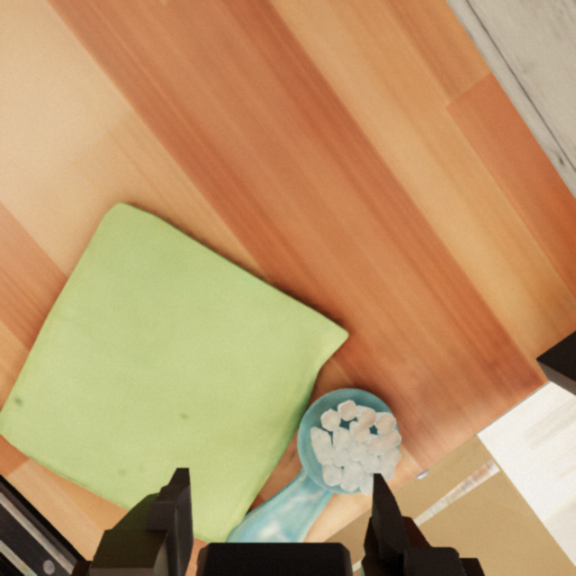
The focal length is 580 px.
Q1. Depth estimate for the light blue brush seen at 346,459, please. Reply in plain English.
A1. I'd say 8.2 in.

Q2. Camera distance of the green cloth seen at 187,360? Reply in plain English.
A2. That's 8.6 in.

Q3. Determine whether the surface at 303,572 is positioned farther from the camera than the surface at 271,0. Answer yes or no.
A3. no

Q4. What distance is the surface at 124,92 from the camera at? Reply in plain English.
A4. 8.0 in from the camera.

